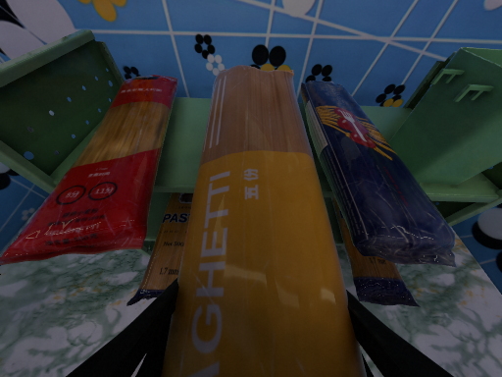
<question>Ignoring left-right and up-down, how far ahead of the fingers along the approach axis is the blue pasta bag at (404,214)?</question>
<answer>4.2 cm</answer>
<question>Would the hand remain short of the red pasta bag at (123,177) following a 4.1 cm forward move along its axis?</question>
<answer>yes</answer>
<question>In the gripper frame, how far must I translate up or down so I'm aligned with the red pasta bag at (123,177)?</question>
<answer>3.6 cm up</answer>
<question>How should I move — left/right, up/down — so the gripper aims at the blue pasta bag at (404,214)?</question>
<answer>10.9 cm right; 1.9 cm up</answer>
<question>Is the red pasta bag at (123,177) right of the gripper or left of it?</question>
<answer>left</answer>
